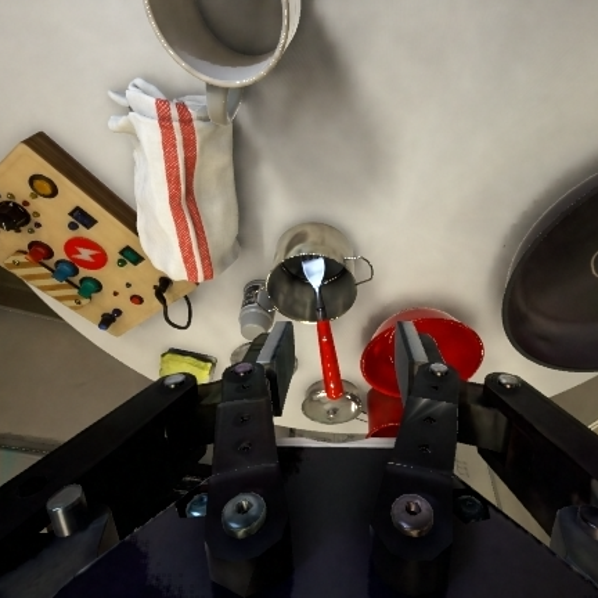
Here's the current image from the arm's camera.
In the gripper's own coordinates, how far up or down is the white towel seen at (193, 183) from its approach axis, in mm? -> up: 54
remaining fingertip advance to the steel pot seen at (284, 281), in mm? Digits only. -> 280
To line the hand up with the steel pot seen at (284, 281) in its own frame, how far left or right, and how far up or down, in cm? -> left: 7.7, down: 6.2
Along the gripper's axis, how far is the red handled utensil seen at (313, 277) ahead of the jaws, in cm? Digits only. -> 25.7
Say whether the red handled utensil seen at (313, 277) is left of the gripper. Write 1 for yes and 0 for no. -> 1
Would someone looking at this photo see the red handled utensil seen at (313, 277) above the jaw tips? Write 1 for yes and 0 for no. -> 1
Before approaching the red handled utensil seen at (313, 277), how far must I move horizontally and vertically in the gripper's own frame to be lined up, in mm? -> left: 40, down: 50
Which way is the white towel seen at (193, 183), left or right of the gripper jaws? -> left
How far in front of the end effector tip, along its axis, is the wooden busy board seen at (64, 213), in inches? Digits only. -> 8.9
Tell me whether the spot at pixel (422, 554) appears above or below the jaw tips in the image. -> below
